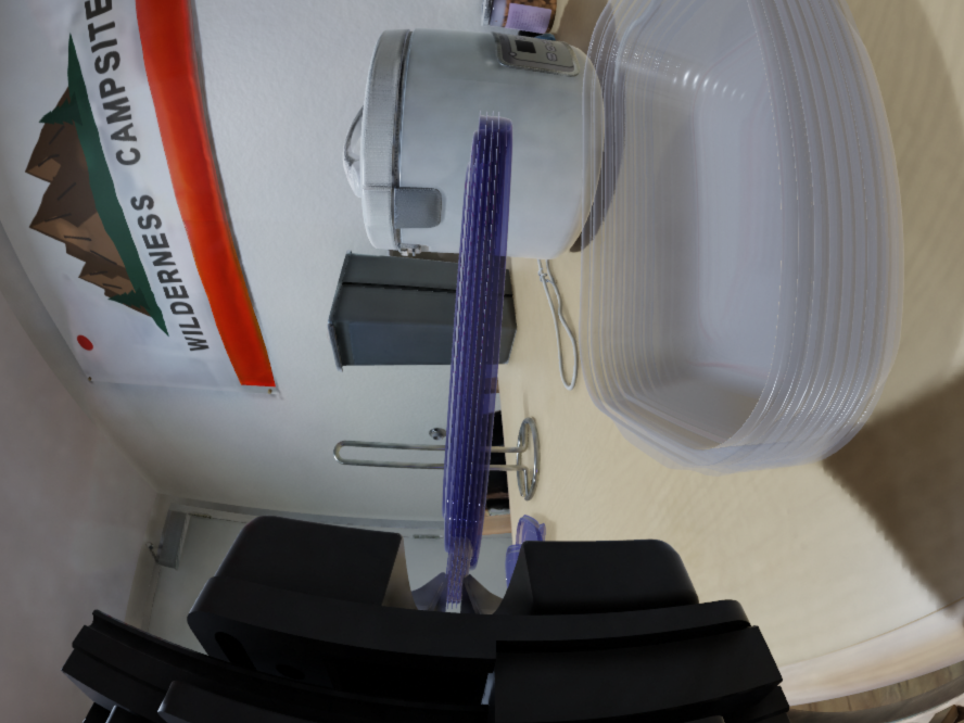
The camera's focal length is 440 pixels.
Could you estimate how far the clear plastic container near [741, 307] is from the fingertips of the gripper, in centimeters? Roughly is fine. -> about 16 centimeters
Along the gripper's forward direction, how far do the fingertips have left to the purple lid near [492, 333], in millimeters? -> about 29 millimeters
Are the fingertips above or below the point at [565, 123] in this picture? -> below
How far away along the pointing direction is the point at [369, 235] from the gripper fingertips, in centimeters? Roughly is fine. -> about 33 centimeters
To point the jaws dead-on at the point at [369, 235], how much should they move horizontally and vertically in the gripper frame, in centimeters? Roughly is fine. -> left by 10 centimeters, up by 9 centimeters
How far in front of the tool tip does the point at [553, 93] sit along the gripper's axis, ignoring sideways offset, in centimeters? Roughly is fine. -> about 29 centimeters
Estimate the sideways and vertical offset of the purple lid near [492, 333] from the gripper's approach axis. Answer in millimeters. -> right by 12 millimeters, up by 85 millimeters
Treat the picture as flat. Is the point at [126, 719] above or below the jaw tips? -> below
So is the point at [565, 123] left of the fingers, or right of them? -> right
